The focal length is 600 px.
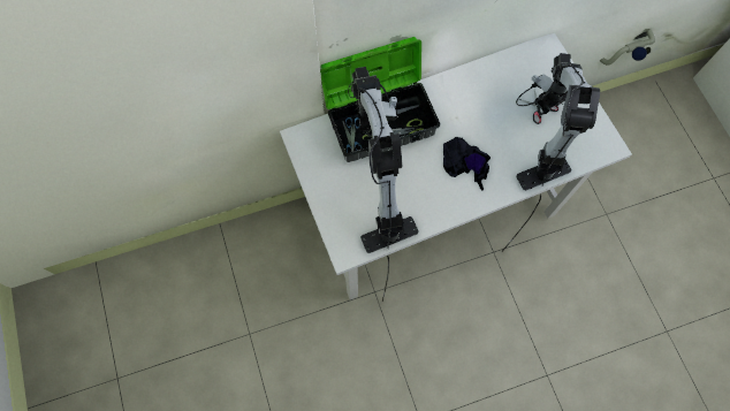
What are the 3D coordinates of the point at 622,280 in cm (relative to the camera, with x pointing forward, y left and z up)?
(281.6, -120.8, -35.1)

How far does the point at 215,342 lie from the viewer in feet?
8.85

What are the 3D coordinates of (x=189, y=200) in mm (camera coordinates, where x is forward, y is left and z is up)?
(2589, 759, 20)

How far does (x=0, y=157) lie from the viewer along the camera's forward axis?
186.7 cm

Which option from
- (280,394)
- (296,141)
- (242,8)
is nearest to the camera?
(242,8)

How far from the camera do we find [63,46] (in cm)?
154.1

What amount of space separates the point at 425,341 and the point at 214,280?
1.01 m

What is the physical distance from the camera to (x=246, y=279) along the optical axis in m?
2.80

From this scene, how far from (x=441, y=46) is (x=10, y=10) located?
1.41m

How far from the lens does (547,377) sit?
265.5 centimetres

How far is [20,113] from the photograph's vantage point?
5.623 feet

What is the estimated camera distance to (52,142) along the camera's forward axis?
6.192ft

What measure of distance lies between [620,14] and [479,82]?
69.8 centimetres

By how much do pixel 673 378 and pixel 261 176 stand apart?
2022mm

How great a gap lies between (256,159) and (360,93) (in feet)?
2.50

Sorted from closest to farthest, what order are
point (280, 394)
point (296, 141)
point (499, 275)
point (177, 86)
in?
point (177, 86), point (296, 141), point (280, 394), point (499, 275)

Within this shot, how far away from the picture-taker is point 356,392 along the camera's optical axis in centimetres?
262.5

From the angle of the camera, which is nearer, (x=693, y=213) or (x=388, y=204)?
(x=388, y=204)

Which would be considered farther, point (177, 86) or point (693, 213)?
point (693, 213)

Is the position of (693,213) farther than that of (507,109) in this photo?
Yes

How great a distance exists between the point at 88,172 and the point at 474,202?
1.38m

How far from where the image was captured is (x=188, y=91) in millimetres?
1889

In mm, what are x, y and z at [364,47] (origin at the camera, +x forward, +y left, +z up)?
(2083, 2, 548)
